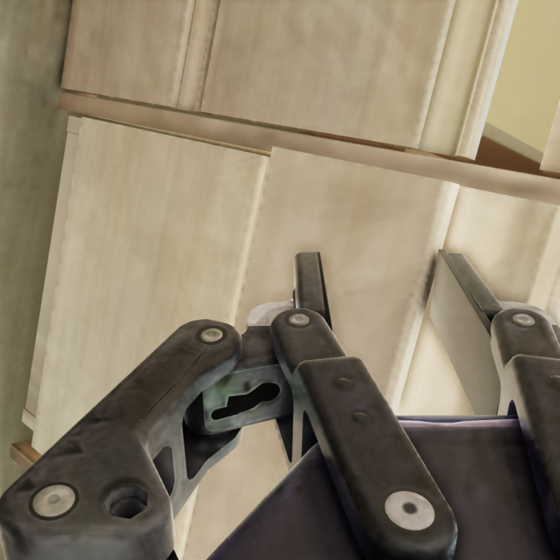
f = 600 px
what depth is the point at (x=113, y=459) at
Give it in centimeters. 8.7 cm
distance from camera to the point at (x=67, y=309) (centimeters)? 66.6 cm
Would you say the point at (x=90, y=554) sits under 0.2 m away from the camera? yes
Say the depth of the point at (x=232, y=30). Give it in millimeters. 516 mm
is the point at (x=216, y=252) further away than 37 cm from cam yes
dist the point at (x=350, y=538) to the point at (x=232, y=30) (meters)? 0.506 m
